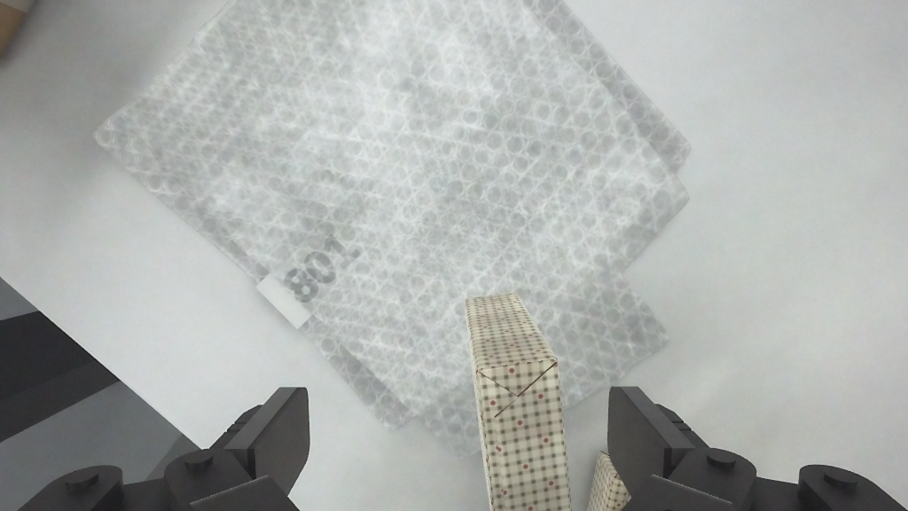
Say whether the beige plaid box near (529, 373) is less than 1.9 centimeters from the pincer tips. No.
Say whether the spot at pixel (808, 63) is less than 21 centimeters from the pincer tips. No.
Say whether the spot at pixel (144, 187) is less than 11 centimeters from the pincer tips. No.
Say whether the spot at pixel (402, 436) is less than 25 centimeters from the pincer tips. Yes.
